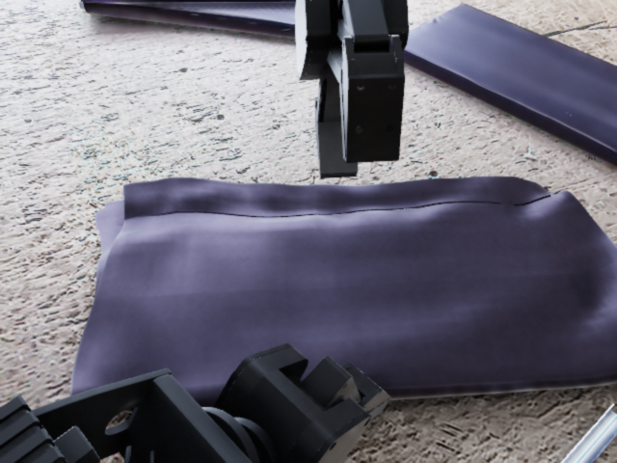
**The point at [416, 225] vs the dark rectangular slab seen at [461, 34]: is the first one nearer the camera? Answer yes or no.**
yes

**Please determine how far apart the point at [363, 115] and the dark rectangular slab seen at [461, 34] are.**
Close to 50.8 cm.

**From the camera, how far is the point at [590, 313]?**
38.2 cm, roughly.

